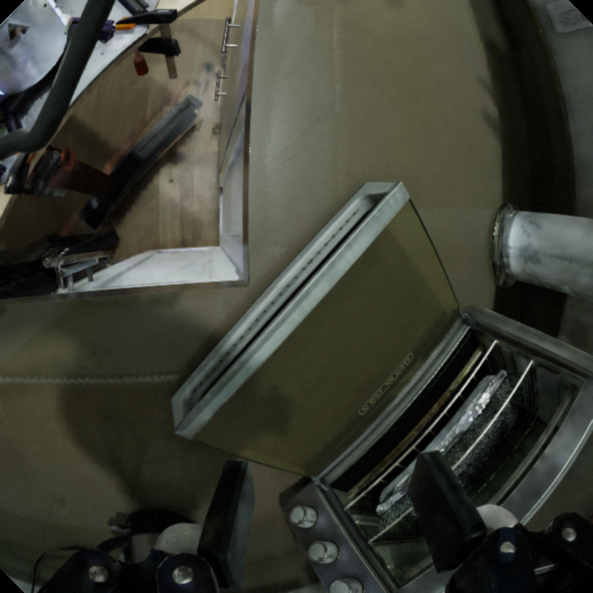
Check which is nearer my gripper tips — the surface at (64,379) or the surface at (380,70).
The surface at (64,379)
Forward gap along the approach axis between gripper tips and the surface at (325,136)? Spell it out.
Two hundred thirty millimetres
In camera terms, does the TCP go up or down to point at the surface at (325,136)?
Up
